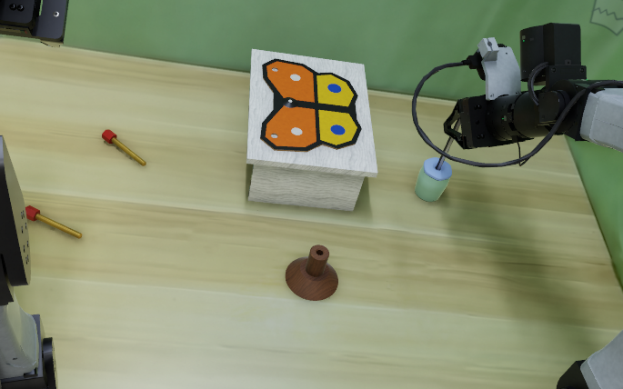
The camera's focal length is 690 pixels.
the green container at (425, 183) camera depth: 41.8 inches
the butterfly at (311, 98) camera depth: 41.1 inches
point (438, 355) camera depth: 35.2 inches
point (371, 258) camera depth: 38.9 inches
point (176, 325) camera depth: 33.7 inches
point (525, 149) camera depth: 48.2 inches
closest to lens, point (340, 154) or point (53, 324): Point (53, 324)
